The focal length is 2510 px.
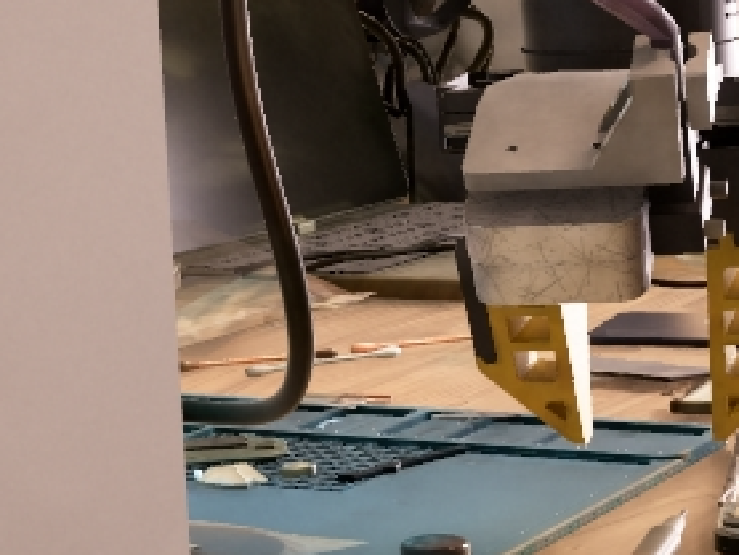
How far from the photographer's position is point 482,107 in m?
0.601

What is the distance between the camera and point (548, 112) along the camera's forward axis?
595 millimetres

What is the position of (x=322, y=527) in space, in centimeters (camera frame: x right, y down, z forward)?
(-1.4, 7.5, 74.9)

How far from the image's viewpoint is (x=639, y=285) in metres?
0.577

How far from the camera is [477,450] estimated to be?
2.757ft

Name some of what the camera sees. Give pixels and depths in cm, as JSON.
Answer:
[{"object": "small dark cylinder", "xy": [437, 548], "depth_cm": 67.8}]

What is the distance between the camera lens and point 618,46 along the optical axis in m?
0.629

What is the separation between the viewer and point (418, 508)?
766mm

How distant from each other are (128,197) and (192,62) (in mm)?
1031

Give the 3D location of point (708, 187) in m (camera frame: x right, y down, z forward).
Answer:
(0.080, -0.021, 0.589)

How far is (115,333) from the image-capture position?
32.0 cm

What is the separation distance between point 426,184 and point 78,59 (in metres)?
1.205

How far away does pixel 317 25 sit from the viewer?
1470 mm
